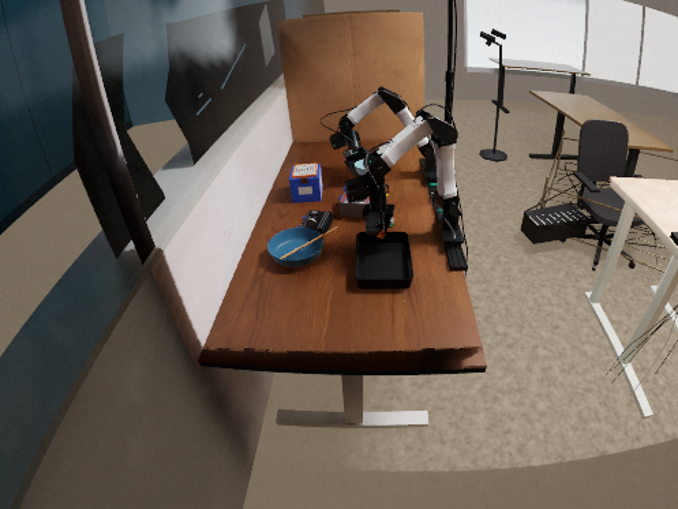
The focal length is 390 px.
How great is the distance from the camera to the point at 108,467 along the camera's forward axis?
571 mm

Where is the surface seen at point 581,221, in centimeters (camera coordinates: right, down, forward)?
(171.5, -21.3, 234.8)

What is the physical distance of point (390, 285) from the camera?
1190mm

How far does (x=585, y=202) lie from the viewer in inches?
89.31

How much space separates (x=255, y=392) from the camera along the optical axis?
1545 mm

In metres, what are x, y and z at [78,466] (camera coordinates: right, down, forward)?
(-0.440, 0.375, 0.489)

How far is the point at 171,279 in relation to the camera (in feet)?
2.86

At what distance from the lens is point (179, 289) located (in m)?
0.91

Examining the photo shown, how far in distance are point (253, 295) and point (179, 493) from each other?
2.147 ft

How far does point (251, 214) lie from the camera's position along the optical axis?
59.81 inches

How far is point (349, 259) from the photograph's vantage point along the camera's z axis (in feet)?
4.39

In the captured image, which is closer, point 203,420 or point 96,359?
point 96,359

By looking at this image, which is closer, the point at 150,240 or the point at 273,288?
the point at 150,240

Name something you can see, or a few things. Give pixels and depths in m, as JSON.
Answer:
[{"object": "black bin", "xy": [374, 269], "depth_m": 1.281}, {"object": "blue bowl", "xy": [314, 250], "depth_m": 1.388}]

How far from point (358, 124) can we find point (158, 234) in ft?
5.24

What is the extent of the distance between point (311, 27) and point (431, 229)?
1.31 metres

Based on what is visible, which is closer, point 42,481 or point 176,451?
point 42,481

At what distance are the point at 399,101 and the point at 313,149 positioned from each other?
76.1 cm
